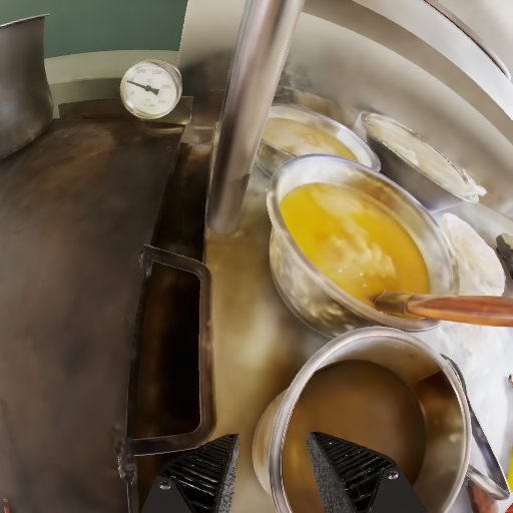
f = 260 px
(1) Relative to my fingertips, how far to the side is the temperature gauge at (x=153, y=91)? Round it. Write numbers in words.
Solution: fifteen centimetres to the left
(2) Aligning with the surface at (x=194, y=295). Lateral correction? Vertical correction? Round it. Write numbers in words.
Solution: eight centimetres to the left; six centimetres up
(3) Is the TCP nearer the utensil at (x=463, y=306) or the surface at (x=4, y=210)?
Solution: the utensil at (x=463, y=306)
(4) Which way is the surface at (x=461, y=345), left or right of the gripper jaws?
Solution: right
